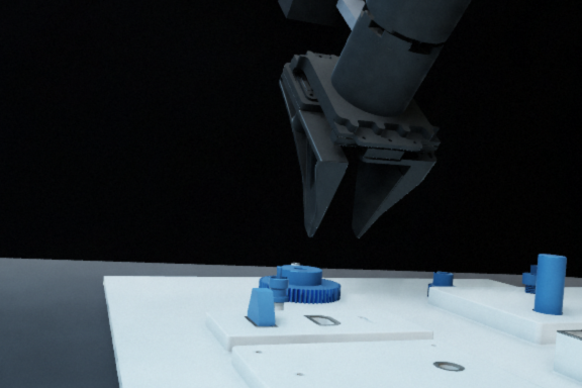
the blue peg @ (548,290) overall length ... 3.7 cm.
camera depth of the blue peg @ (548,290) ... 33.3 cm.
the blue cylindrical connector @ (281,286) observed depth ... 33.5 cm.
